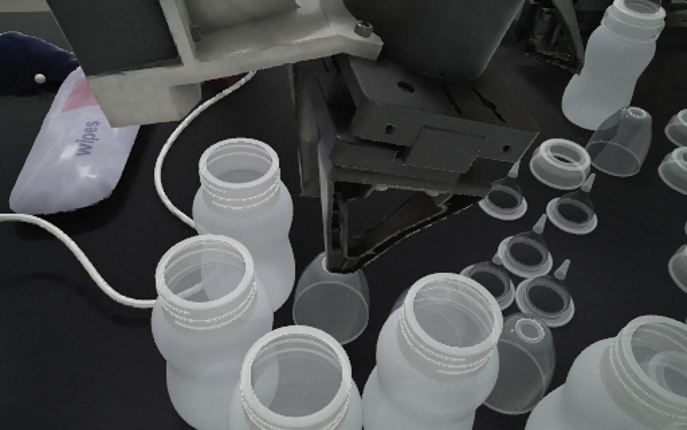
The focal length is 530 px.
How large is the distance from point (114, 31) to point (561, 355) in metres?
0.278

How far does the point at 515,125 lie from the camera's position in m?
0.168

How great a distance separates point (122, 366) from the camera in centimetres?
28.1

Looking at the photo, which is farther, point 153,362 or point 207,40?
point 153,362

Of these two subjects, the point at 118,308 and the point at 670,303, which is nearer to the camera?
the point at 118,308

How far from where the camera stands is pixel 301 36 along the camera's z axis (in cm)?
16.0

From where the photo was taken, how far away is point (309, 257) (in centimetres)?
34.2

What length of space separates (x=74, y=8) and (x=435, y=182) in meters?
0.120

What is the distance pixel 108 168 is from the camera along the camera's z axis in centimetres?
35.2

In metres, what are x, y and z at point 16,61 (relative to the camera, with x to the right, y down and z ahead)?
(-0.270, -0.127, 0.440)

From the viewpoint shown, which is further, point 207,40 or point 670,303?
point 670,303

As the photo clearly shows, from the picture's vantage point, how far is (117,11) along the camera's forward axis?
14.9 centimetres

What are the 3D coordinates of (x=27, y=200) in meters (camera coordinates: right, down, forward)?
(-0.196, -0.009, 0.330)

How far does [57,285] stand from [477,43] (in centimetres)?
27.4

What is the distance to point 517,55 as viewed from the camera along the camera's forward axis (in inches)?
21.74

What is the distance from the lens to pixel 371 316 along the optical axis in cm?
31.4

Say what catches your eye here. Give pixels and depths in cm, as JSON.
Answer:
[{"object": "white baby bottle", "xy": [595, 100], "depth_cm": 44.1}, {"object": "white power cable", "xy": [137, 303], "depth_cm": 29.5}, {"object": "teat", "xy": [533, 247], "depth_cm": 33.8}]

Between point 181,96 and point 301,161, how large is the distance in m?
0.088
